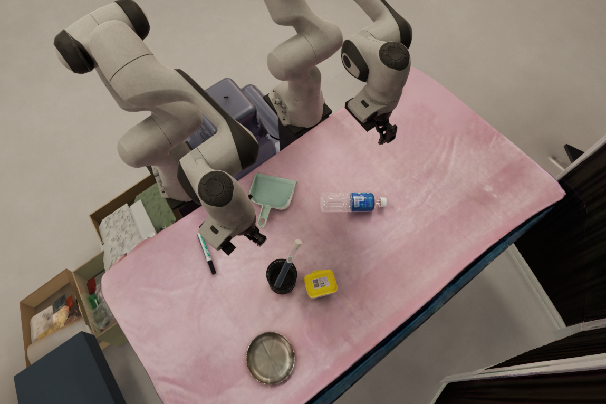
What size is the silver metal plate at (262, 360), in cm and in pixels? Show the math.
Actual size ≈ 13.9 cm
Opposite edges: (245, 358), (294, 358)
Size in the image = 294 - 245 = 49 px
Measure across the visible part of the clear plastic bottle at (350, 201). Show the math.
Actual size ≈ 19.6 cm
Opposite edges: (320, 202), (380, 201)
Size in the image = √((380 - 320)² + (202 - 201)²) = 60 px
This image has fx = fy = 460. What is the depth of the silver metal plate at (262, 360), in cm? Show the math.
Depth = focal length × actual size / size in the image = 460 × 13.9 / 49 = 130.5 cm
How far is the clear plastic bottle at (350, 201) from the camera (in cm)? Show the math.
Depth = focal length × actual size / size in the image = 460 × 19.6 / 60 = 150.3 cm
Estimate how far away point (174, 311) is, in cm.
138.7
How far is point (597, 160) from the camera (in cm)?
145.4
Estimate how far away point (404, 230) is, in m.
1.471
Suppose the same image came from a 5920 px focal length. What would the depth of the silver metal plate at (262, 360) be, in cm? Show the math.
Depth = focal length × actual size / size in the image = 5920 × 13.9 / 49 = 1679.3 cm
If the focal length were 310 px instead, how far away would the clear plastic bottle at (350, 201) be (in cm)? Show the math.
Depth = focal length × actual size / size in the image = 310 × 19.6 / 60 = 101.3 cm
